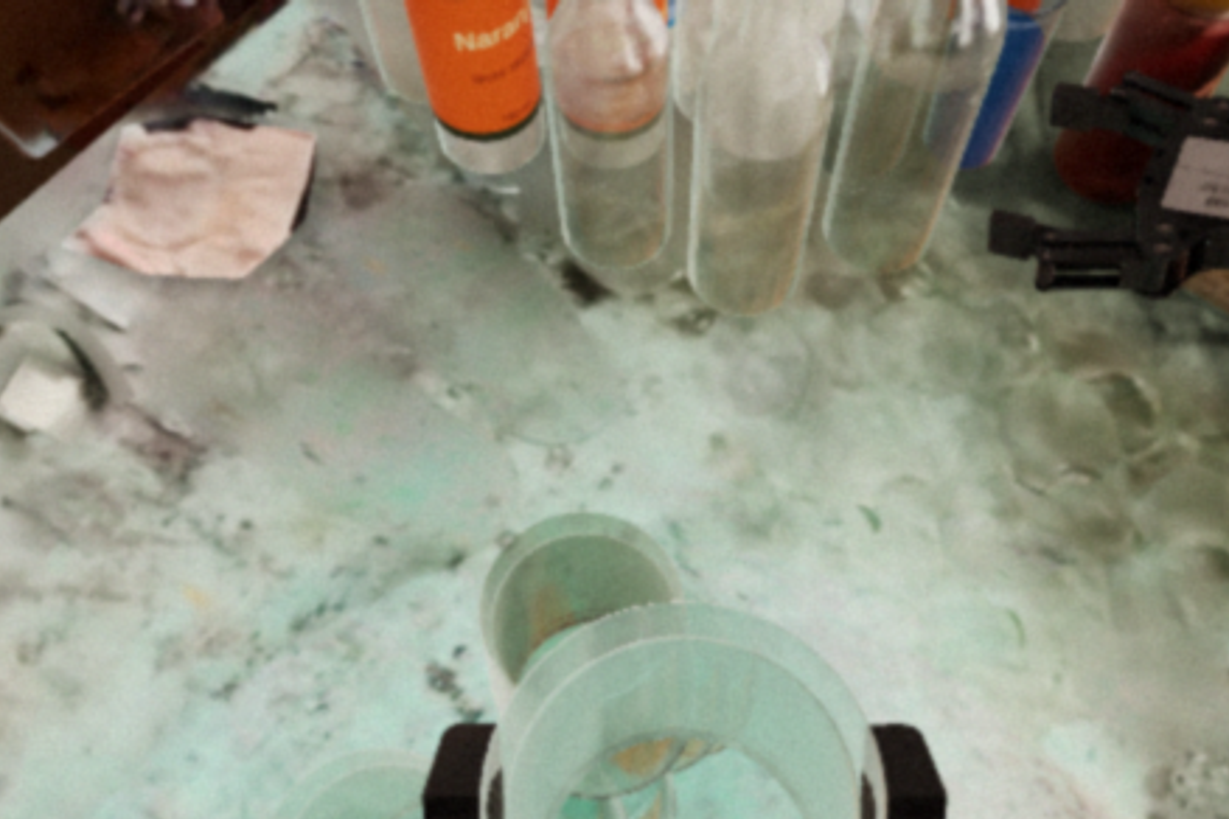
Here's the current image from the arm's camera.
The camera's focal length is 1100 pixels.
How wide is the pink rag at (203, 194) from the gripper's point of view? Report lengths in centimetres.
12.9 centimetres
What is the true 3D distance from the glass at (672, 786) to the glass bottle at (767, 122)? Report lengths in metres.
0.465 metres
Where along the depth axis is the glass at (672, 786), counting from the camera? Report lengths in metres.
0.138 metres
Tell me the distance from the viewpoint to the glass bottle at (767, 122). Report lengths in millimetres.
537 millimetres
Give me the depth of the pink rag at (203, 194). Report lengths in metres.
0.715 metres
